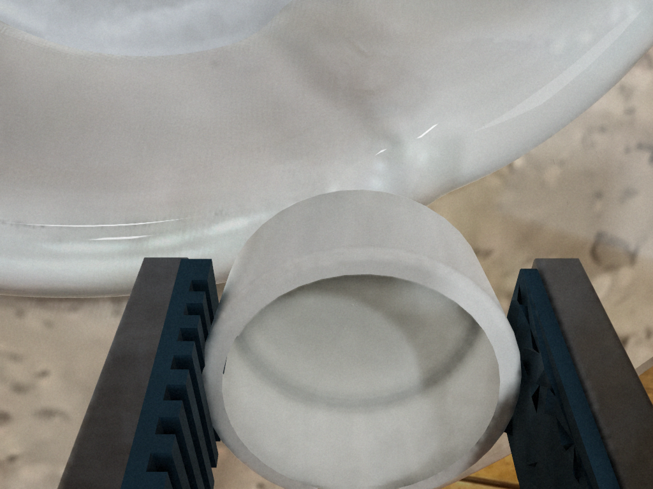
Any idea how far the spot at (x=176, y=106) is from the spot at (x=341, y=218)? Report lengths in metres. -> 0.117
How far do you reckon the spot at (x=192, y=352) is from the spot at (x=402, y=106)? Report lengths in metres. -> 0.088
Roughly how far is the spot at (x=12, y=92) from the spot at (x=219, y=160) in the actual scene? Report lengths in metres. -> 0.071
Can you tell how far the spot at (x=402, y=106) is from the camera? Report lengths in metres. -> 0.140
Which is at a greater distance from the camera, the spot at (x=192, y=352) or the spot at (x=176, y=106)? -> spot at (x=176, y=106)
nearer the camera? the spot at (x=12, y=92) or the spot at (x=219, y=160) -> spot at (x=219, y=160)
